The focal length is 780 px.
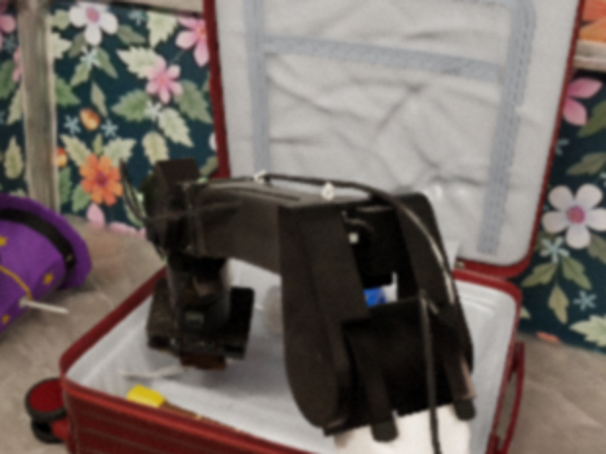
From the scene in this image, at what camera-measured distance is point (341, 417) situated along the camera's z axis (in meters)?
0.42

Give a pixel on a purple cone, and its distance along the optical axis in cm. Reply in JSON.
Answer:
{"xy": [43, 231], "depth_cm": 100.1}

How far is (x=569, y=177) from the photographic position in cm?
103.2

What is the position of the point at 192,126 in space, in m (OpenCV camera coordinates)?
(-0.171, -0.156, 1.214)

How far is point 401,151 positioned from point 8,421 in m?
0.55

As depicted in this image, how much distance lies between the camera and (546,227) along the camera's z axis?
1.07 metres

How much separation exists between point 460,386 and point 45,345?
68.5cm

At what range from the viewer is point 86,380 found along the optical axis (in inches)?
30.55

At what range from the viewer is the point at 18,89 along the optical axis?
4.138 ft

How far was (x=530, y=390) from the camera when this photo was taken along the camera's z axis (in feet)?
3.19

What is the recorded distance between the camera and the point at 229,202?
1.866 ft

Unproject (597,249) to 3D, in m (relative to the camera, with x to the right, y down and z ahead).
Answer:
(0.393, 0.030, 1.050)

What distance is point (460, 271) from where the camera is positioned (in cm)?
98.8
